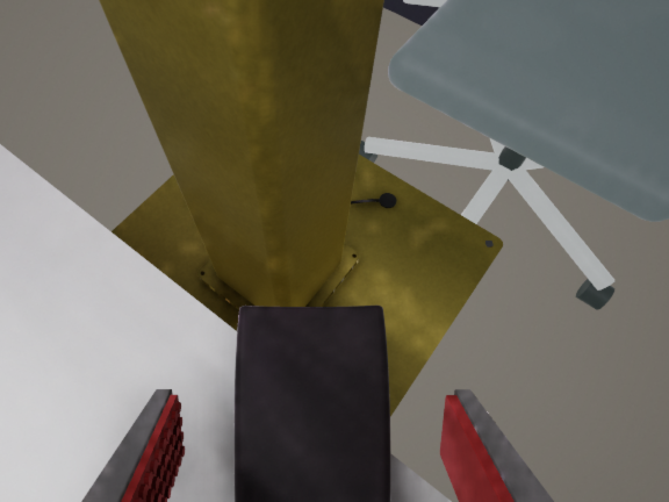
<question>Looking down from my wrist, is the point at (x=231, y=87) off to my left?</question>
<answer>yep</answer>
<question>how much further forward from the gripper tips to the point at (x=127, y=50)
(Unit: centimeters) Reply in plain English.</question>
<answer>Looking down the gripper's axis, the fingertips are behind the point at (x=127, y=50) by 21.2 centimeters.</answer>
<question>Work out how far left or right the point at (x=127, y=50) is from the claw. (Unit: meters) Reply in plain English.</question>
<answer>Relative to the jaws, the side-to-side position of the point at (x=127, y=50) is 0.122 meters left.</answer>
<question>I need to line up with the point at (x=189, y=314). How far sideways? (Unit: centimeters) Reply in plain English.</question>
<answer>To line the gripper up with the point at (x=189, y=314), it needs to move 4.9 centimeters left.</answer>
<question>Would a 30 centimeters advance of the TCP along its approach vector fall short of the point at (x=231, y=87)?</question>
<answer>nope</answer>
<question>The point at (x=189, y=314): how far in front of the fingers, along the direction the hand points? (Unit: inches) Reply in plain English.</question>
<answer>For the fingertips to be even with the point at (x=189, y=314), the arm must advance 1.7 inches.</answer>
